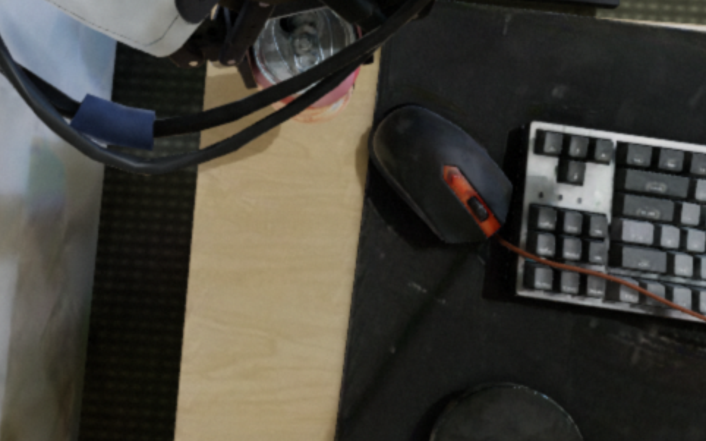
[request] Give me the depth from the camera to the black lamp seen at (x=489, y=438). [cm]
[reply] 48.2 cm
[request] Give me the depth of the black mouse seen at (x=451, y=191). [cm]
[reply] 45.3 cm
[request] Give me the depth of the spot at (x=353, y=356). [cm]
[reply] 49.5 cm
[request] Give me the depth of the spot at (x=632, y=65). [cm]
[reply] 50.3 cm
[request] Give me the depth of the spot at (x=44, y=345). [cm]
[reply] 101.8 cm
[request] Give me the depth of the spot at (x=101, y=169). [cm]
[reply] 120.1 cm
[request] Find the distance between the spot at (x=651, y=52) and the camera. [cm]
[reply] 50.3 cm
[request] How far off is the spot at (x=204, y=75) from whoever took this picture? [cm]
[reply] 122.1 cm
